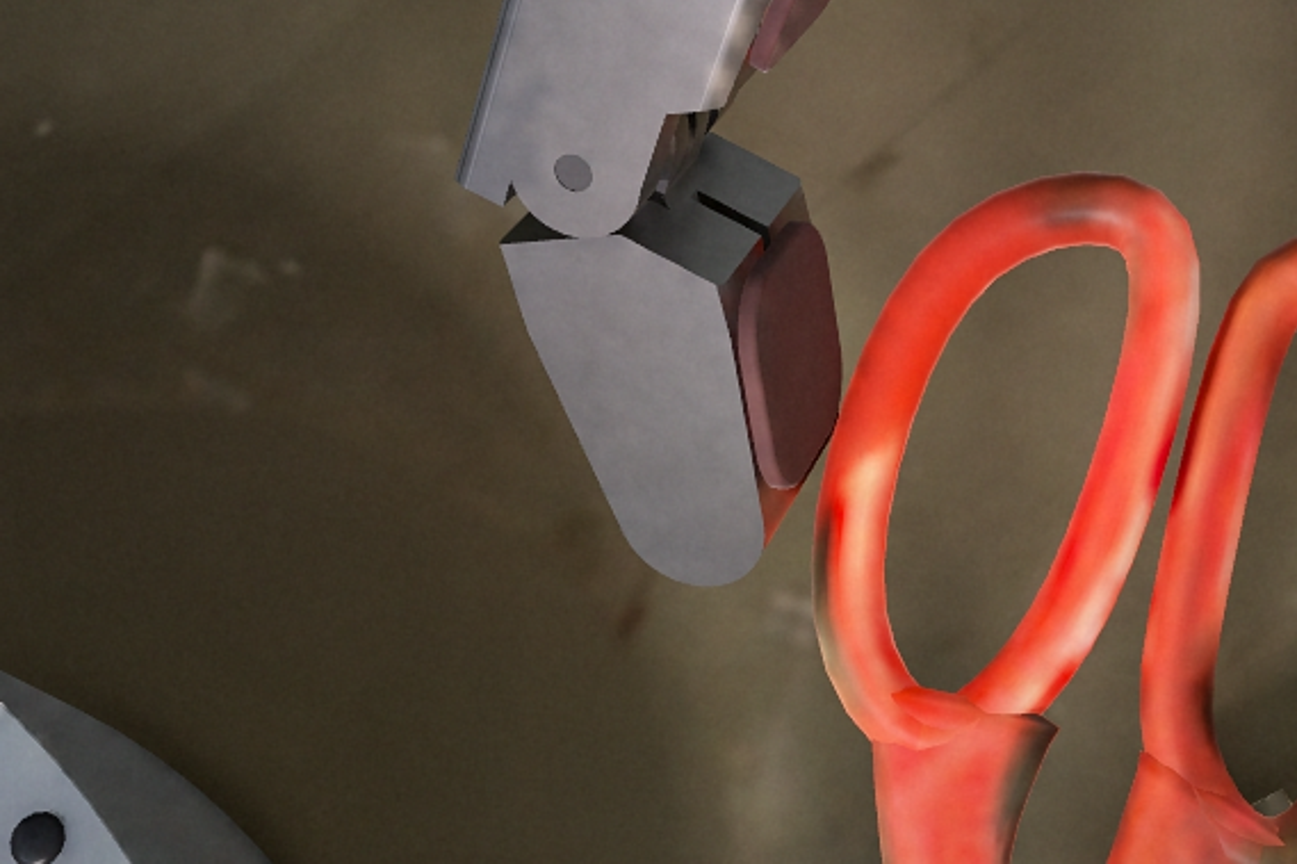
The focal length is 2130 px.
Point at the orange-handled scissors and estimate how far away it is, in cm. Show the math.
Pixel: (972, 753)
Edges: (877, 814), (1092, 171)
Size in pixels = sqrt((1092 - 877)^2 + (814 - 171)^2) = 678 px
True size ≈ 9.5 cm
Distance from the camera = focal length * true size / size in pixels = 2130 * 9.5 / 678 = 29.8 cm
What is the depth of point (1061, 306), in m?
0.486
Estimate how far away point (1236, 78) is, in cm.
50.3
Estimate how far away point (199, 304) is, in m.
0.507
